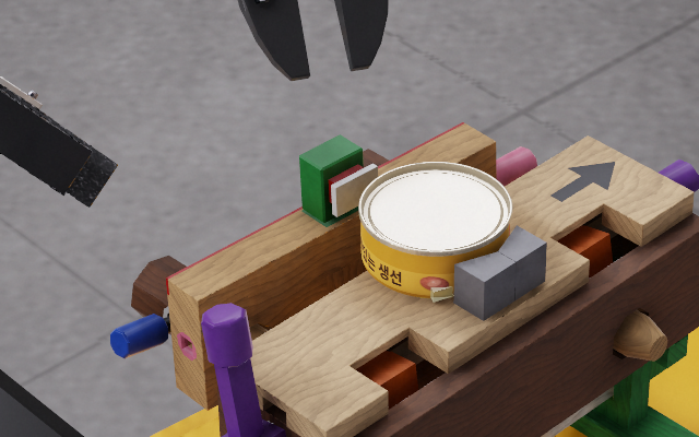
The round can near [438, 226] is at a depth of 4.2 ft.
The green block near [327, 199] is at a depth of 4.4 ft.
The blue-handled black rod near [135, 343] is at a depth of 4.3 ft.
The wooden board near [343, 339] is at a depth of 4.1 ft.
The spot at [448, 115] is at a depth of 10.6 ft.
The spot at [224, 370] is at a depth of 3.9 ft.
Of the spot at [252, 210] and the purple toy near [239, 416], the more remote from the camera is the spot at [252, 210].
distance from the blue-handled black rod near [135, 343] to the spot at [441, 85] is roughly 6.6 ft
